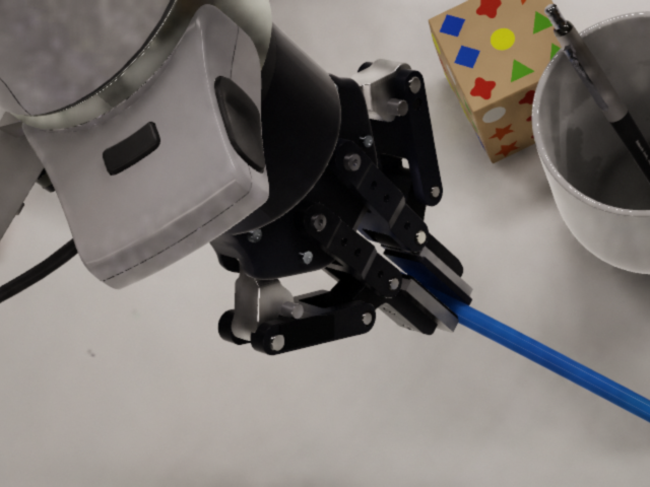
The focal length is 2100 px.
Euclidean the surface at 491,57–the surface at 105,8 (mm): 304
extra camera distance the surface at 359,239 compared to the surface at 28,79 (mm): 118
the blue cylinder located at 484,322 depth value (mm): 837
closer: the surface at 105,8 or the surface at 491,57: surface at 105,8
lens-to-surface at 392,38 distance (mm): 1001
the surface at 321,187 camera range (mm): 772
